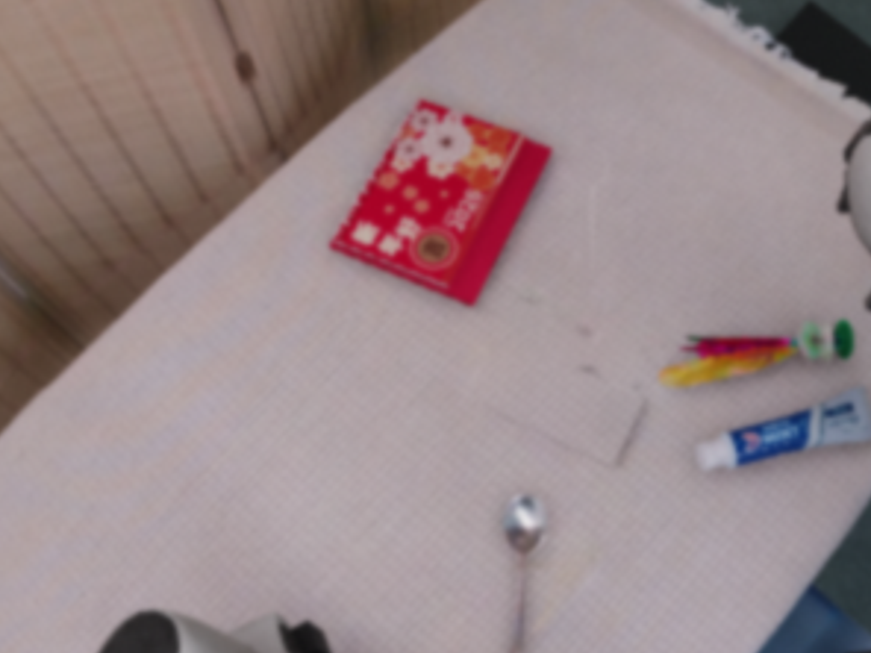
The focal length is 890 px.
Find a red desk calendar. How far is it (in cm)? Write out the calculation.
Position in the image: (460, 227)
Opposite edges: (374, 164), (511, 233)
Size in the image = √((511 − 374)² + (233 − 164)²) = 153 px
Physical size ≈ 17.2 cm
Distance = focal length × physical size ÷ size in the image = 890 × 17.2 ÷ 153 = 100.1 cm
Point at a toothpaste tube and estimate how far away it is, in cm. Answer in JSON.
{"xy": [845, 407], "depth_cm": 81.1}
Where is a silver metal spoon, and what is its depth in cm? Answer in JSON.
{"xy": [528, 516], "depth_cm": 80.8}
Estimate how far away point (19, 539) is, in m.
0.82
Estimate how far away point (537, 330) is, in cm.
88.8
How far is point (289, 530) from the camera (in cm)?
81.7
